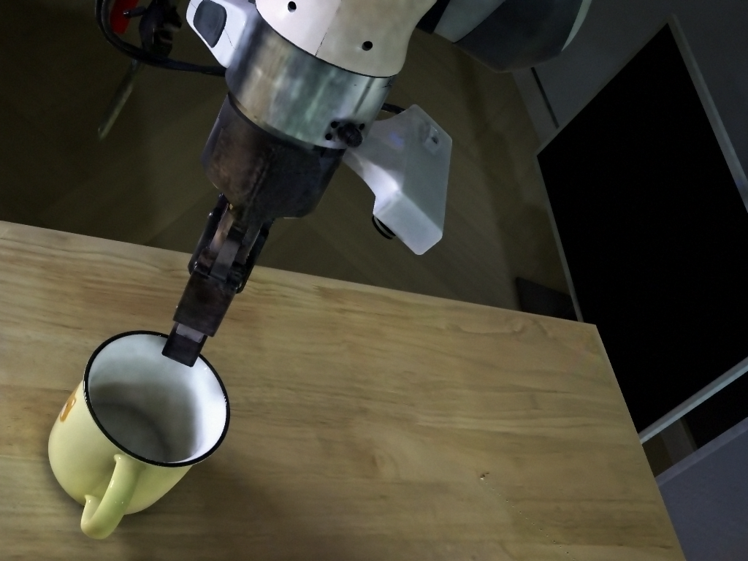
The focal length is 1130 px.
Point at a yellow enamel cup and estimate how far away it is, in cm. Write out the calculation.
Location: (114, 441)
Edge pixels: (58, 482), (205, 358)
Size in the image = √((205 − 58)² + (482 − 358)²) = 192 px
Real size ≈ 11.9 cm
Depth = focal length × real size ÷ size in the image = 1130 × 11.9 ÷ 192 = 70.0 cm
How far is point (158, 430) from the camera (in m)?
0.769
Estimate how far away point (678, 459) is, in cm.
224.2
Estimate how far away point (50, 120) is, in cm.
187.9
